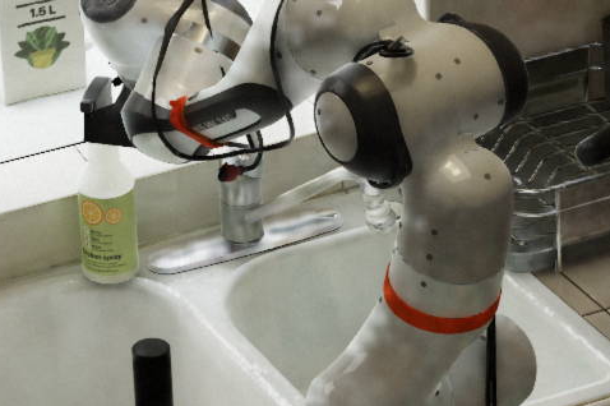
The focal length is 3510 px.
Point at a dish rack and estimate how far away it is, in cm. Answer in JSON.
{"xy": [554, 95], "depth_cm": 435.2}
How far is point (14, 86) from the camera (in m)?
4.29
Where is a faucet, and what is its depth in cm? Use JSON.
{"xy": [235, 197], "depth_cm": 411.7}
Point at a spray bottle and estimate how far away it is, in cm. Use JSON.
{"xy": [109, 222], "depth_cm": 405.2}
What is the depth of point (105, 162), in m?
4.03
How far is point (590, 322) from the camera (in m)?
4.00
